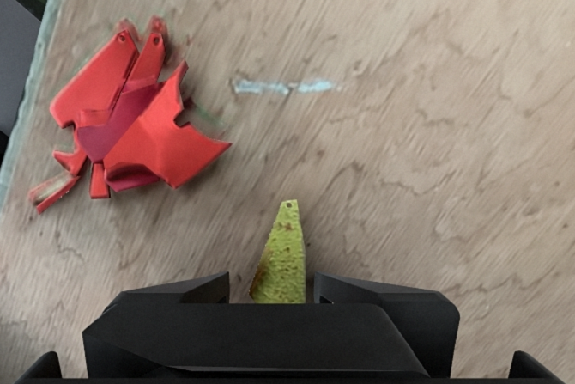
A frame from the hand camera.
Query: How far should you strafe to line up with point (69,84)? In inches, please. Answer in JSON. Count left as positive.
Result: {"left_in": 3.6}
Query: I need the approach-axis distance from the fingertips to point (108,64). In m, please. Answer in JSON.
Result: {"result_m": 0.005}
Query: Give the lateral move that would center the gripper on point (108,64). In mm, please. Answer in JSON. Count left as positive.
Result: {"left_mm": 73}
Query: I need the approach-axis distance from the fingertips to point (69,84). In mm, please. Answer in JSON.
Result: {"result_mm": 5}
